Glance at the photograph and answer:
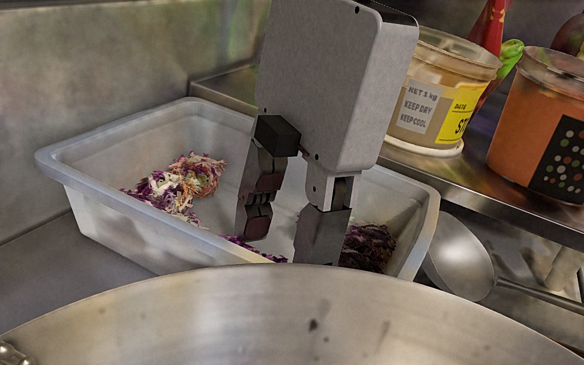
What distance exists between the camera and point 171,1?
24.25 inches

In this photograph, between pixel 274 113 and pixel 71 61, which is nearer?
pixel 274 113

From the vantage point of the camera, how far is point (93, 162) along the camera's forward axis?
0.554m

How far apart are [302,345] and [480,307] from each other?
5.39 inches

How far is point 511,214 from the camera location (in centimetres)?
59.5

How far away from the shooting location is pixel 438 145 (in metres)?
0.674

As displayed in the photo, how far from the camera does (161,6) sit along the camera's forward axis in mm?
602

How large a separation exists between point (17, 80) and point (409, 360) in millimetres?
438

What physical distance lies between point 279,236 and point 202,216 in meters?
0.108

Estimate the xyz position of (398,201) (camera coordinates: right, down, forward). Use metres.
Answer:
(0.141, 0.025, 0.620)

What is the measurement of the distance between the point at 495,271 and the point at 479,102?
306 millimetres

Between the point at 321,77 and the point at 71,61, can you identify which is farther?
the point at 71,61

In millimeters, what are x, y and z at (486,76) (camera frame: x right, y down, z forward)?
(259, -141, 626)

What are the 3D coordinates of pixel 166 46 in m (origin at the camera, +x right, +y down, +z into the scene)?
(-0.171, -0.185, 0.639)

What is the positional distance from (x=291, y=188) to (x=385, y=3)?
72.7 centimetres

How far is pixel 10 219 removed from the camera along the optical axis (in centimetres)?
51.4

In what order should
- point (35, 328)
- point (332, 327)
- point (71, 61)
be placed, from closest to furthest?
point (35, 328) → point (332, 327) → point (71, 61)

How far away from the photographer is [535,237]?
2.627ft

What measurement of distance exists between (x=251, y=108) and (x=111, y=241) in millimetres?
281

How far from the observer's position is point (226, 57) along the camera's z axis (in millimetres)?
790

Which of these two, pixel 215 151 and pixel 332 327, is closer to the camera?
pixel 332 327

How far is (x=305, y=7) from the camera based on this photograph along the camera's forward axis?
1.272ft

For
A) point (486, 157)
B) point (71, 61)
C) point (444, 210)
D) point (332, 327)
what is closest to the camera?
point (332, 327)
